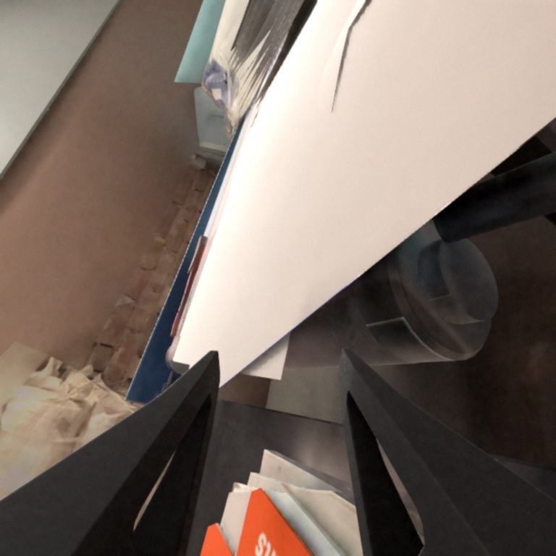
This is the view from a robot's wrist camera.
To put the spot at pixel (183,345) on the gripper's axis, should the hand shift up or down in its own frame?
To aim directly at the spot at pixel (183,345), the end effector must shift, in its own frame, down.
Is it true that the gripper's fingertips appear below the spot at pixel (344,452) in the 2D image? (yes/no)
No.
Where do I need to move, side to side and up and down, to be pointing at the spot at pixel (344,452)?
To face the spot at pixel (344,452) head-on, the hand should translate 80 mm to the right and 290 mm down.
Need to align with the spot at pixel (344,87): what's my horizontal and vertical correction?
Along its own axes, the gripper should go toward the spot at pixel (344,87) by 39 mm to the right and 98 mm up.
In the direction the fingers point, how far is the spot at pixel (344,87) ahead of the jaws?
Along the tool axis, the spot at pixel (344,87) sits beyond the tool tip by 140 mm.
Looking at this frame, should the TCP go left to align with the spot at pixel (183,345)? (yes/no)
Yes.
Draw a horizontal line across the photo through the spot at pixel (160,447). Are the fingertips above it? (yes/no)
Yes.
